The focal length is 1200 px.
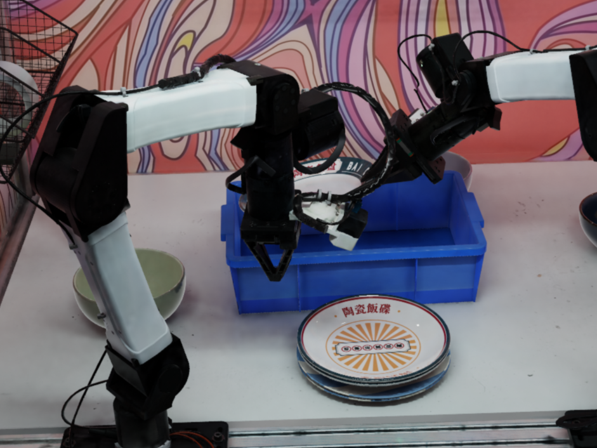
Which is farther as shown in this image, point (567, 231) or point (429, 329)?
point (567, 231)

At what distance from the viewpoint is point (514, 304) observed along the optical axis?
170.0 cm

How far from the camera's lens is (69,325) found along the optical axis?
1.690 meters

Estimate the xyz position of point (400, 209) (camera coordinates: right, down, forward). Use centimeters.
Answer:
(15.9, -2.2, 187.1)

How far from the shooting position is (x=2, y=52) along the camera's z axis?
2.010 meters

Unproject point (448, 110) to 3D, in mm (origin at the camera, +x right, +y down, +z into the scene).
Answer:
(198, -150, 1582)

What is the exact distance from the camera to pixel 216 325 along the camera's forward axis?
5.504ft

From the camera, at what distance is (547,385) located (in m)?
1.532

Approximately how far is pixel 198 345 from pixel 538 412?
46.3 cm

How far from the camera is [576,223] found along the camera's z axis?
1.898 meters

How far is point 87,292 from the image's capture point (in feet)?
5.576

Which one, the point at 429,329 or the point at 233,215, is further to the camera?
the point at 233,215

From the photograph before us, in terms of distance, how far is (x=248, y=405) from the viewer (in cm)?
151.6

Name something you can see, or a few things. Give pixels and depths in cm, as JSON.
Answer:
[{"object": "black wire basket", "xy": [52, 89], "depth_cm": 162.9}, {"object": "white plate", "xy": [356, 329], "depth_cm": 161.5}]

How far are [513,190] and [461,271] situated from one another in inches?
14.60

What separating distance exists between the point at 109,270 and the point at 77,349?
38.9 cm

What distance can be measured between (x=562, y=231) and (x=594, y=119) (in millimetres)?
584

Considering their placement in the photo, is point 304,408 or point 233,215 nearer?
point 304,408
